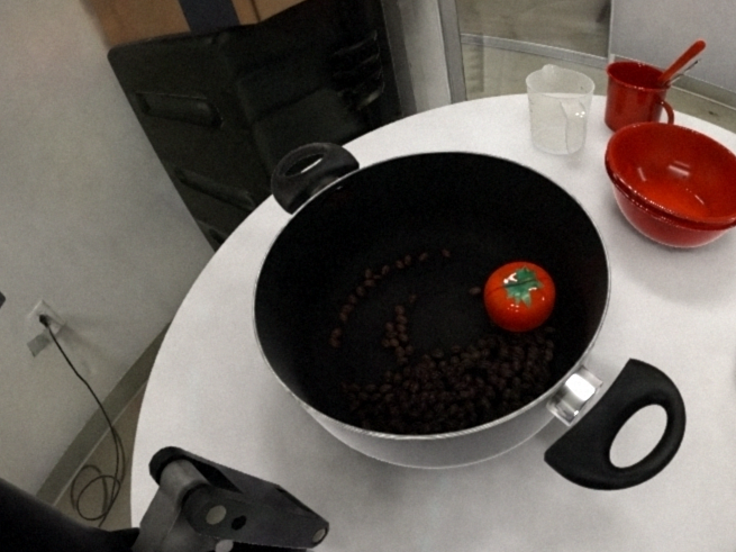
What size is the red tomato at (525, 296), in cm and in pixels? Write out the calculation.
Actual size ~ 5.6 cm
Edges: (484, 296), (554, 296)
Apparent size = 554 - 484 = 70 px
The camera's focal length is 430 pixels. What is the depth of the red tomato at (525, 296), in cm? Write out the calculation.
Depth = focal length * actual size / apparent size = 430 * 5.6 / 70 = 34.4 cm
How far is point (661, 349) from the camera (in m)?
0.332
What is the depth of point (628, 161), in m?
0.426
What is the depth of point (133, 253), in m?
1.092
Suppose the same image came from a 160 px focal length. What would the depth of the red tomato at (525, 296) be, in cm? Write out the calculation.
Depth = focal length * actual size / apparent size = 160 * 5.6 / 70 = 12.8 cm
